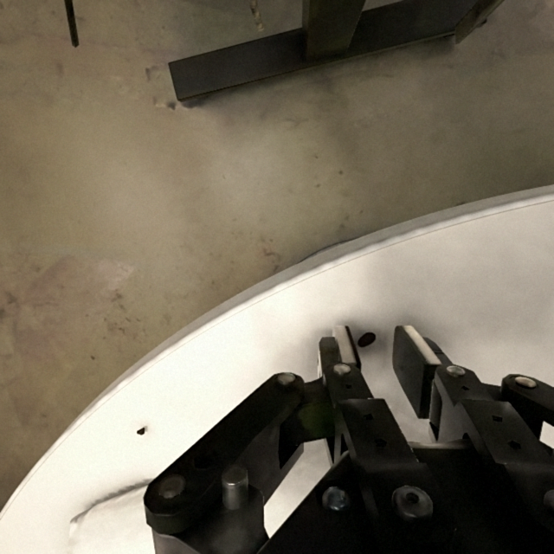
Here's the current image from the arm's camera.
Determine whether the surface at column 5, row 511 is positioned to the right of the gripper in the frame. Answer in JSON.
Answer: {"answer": false}
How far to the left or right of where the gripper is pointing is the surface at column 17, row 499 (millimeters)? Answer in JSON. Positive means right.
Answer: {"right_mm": -188}
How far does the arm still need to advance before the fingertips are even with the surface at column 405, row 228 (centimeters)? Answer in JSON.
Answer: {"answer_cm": 1.7}
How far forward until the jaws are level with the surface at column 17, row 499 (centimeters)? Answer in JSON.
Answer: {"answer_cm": 0.8}
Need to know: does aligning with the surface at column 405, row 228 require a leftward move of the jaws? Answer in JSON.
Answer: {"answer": false}
